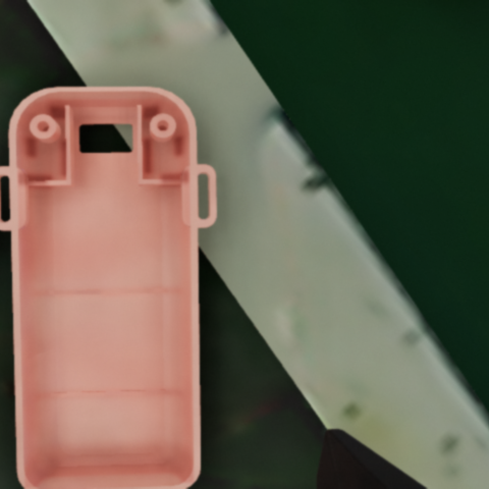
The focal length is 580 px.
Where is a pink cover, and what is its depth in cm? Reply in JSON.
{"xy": [75, 236], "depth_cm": 14.0}
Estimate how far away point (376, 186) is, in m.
0.16
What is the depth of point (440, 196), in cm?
16.0
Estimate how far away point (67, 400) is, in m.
0.14
